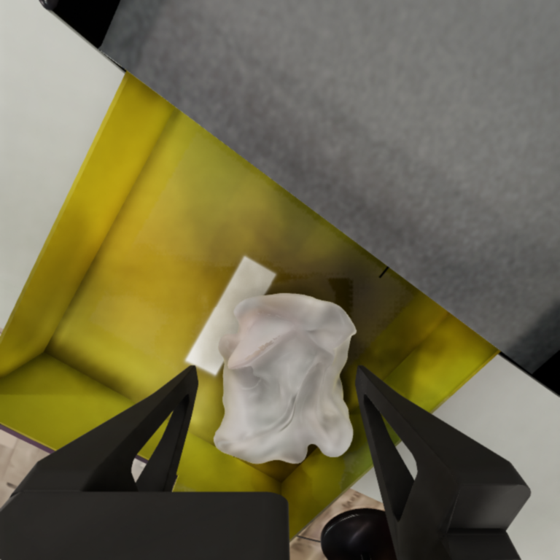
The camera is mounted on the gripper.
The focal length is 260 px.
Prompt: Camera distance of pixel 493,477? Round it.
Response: Roughly 7 cm from the viewpoint.

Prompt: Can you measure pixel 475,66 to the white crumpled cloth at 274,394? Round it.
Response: They're about 16 cm apart.

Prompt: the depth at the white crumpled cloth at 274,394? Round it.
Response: It's roughly 15 cm from the lens.

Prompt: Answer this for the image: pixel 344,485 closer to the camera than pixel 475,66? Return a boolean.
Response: false

